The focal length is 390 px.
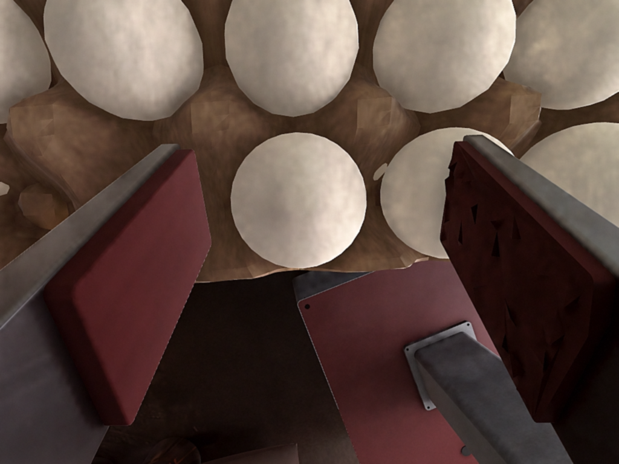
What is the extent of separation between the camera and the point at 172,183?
62 mm

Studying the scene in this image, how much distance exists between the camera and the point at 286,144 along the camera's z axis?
0.107 meters

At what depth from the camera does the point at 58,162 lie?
0.397ft

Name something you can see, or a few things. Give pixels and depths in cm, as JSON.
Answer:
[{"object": "egg trays", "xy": [31, 202], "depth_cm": 14.8}]

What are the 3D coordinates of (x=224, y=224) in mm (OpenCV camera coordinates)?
(-31, -3, 143)

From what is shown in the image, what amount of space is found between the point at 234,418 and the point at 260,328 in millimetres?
308

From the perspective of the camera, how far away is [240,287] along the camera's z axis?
121.2 centimetres

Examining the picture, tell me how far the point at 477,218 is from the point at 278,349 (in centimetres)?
124.5

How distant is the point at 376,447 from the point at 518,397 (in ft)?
1.446

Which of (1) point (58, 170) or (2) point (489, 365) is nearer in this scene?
(1) point (58, 170)

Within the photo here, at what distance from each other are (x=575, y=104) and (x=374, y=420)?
3.227 feet

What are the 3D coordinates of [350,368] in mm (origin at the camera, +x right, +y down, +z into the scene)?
(100, 332, 953)

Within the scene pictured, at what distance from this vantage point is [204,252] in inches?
3.08

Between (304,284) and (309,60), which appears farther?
(304,284)

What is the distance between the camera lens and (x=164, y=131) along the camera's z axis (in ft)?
0.434

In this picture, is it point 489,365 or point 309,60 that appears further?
point 489,365

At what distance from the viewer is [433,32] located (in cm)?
10.9

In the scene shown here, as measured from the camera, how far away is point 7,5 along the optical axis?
0.110 m
